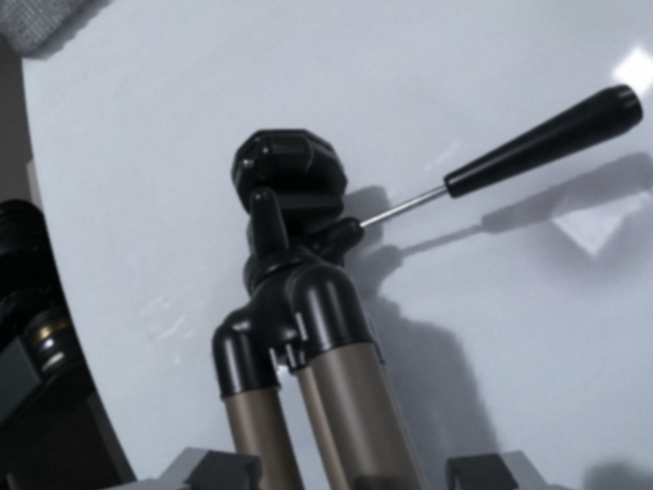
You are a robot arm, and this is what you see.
The distance from the camera to the point at (278,202) is 19.4 centimetres.
Between the point at (255,382) and the point at (400,478), the one more in the foreground is the point at (400,478).
For the point at (288,336) versus the point at (329,213), the deeper object is the point at (329,213).
From the viewpoint of this photo, the tripod at (284,324) is 15.7 centimetres away.
